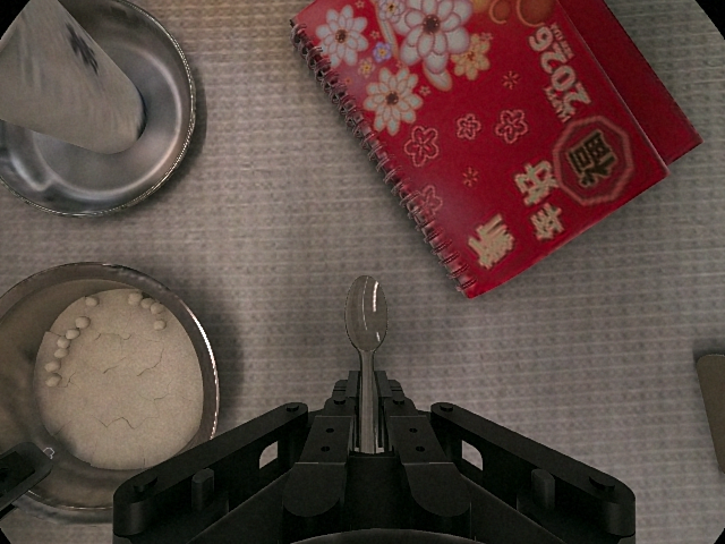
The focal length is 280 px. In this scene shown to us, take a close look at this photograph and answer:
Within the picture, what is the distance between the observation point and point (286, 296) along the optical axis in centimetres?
18.3

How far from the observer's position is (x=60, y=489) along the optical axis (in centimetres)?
15.1

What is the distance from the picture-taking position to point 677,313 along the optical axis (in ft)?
0.590

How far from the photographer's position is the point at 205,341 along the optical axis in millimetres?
142

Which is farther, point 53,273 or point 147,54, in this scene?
point 147,54

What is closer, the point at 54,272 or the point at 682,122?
the point at 54,272

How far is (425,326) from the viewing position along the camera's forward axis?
0.594 ft

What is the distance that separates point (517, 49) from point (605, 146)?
0.079 meters

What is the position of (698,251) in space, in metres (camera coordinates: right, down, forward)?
(0.218, -0.014, 0.181)

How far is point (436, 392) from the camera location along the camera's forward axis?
0.591ft

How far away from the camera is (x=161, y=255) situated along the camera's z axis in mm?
184

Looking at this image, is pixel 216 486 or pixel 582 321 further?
pixel 582 321

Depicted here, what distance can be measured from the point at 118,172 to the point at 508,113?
9.92 inches

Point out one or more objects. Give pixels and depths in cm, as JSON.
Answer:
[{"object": "red calendar", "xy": [482, 119], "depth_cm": 16.9}]

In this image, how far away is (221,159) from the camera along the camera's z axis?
185 mm

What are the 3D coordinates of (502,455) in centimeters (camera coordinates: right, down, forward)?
(4.2, 5.5, 8.4)

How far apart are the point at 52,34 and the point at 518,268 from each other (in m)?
0.255
